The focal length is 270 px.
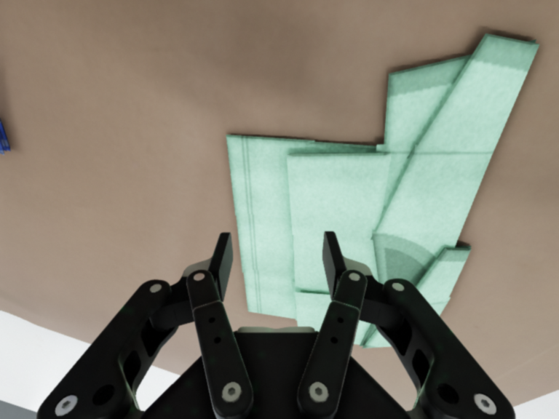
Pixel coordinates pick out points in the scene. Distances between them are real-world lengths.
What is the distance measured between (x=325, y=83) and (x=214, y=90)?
87 millimetres

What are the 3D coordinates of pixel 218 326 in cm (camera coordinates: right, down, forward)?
(-2.2, 4.2, 9.8)

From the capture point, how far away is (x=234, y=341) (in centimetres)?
9.3

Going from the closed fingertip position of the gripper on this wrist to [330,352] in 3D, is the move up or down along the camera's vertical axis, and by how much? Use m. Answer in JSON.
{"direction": "down", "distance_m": 0.028}

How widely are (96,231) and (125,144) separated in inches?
5.81

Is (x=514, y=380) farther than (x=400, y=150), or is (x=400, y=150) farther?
(x=514, y=380)

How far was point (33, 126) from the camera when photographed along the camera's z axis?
0.27 m

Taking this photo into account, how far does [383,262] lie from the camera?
26.5 centimetres

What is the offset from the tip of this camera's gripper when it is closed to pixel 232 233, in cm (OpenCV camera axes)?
(-5.1, 0.7, 12.7)

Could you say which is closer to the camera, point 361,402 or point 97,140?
point 361,402

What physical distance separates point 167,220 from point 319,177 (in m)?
0.18

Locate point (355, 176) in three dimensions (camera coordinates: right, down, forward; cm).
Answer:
(6.2, -2.7, 22.3)

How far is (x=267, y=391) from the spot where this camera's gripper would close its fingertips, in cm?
9.8

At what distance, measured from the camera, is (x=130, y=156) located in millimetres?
267

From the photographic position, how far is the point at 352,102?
204 millimetres

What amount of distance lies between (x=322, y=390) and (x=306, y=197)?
176 mm

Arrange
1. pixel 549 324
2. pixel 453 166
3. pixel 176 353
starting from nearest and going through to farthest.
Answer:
pixel 453 166 → pixel 549 324 → pixel 176 353

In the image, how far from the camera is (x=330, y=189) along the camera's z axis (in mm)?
234

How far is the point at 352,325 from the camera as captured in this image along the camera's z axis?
0.324ft

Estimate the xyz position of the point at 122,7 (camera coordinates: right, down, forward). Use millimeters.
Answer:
(-112, -144, 194)

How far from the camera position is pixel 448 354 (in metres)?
0.09

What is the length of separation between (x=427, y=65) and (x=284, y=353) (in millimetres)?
193

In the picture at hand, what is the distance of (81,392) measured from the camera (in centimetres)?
8.3

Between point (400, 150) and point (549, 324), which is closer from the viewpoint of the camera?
point (400, 150)

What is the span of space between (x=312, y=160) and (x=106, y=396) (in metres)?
0.19

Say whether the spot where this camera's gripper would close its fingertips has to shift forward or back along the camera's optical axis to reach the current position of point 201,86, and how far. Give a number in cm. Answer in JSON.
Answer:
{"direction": "forward", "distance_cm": 4.0}

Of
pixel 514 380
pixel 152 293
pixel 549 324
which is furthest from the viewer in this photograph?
pixel 514 380
